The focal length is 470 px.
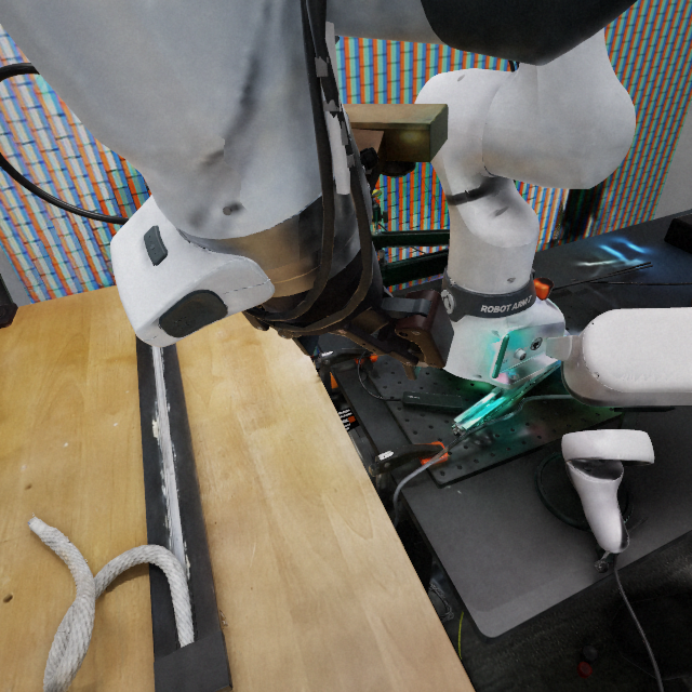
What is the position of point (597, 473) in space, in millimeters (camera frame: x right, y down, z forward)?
(271, 137, 511)

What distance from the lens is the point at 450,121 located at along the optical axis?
53.2 centimetres

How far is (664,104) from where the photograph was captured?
5.616ft

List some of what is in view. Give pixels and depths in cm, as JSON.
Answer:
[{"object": "black long rail", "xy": [165, 508], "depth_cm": 60.6}, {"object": "white braided rope", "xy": [76, 626], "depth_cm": 45.0}, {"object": "headset", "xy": [597, 359], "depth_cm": 49.3}, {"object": "hand controller", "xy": [600, 474], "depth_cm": 50.9}, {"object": "slim dark box", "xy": [411, 397], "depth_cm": 71.2}]

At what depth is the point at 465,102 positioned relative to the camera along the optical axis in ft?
1.697

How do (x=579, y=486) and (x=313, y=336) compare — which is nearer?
(x=313, y=336)

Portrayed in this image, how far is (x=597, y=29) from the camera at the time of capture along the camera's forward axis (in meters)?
0.154

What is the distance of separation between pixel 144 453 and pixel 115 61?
64.4 centimetres

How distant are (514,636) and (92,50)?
1362 millimetres

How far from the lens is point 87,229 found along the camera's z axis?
120.9cm

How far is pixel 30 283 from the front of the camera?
4.023 feet

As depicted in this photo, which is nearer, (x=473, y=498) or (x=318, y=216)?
(x=318, y=216)

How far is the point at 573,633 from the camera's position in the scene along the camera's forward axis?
113.7 cm

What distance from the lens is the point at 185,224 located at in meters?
0.183

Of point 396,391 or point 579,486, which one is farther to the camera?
point 396,391

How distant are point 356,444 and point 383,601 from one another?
3.551ft

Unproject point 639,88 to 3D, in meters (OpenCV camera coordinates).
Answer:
(1.011, -0.888, 1.631)

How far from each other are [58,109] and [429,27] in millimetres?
1193
